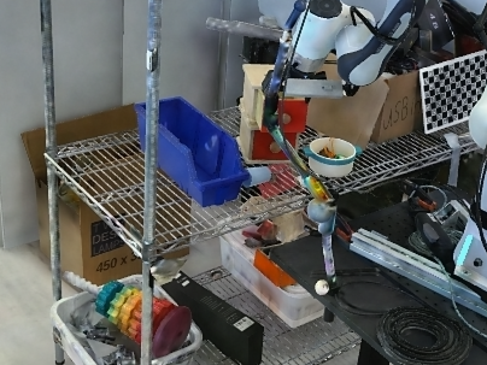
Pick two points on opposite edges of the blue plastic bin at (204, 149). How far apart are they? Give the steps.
Real size ≈ 17.6 cm
Edges: (172, 179), (218, 125)
Size in the image = √((218 - 172)² + (179 - 125)²) = 71 px
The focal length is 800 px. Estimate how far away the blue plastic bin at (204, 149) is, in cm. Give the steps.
Depth = focal length × real size / size in the image = 800 × 17.6 / 71 = 198.3 cm
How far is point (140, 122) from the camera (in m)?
2.085
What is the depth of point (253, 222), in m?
1.921
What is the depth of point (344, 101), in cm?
233.1
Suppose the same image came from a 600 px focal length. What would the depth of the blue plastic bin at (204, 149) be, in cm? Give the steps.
Depth = focal length × real size / size in the image = 600 × 17.6 / 71 = 148.7 cm
